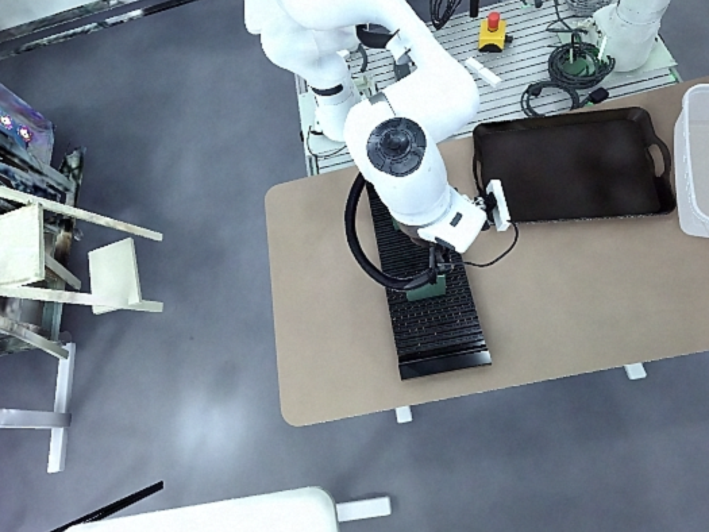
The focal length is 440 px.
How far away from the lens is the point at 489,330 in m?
0.91

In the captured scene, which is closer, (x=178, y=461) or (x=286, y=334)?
(x=286, y=334)

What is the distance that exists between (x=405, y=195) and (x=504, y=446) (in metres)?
1.43

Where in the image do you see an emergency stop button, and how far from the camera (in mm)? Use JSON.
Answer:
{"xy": [488, 42], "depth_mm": 1285}

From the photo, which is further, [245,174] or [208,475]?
[245,174]

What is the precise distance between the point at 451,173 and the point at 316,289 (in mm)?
433

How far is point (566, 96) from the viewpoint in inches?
47.94

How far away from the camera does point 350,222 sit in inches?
27.15

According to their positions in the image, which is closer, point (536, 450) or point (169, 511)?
point (169, 511)

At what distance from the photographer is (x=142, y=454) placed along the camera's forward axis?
1.89 m

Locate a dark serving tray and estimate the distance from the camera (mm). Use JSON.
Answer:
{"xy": [608, 174], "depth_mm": 967}

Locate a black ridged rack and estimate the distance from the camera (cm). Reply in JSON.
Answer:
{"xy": [412, 365], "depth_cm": 86.5}

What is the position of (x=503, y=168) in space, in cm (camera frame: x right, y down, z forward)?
(35.5, -23.5, 102.6)

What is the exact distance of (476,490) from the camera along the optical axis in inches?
62.62

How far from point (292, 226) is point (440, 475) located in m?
1.12

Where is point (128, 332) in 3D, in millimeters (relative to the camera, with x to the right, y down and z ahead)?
(-1081, 317, 2114)

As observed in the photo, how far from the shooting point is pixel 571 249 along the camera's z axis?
933 millimetres

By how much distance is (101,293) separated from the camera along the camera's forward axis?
1.80 meters

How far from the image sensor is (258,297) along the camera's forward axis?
2039 millimetres

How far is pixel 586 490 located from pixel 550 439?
7.28 inches
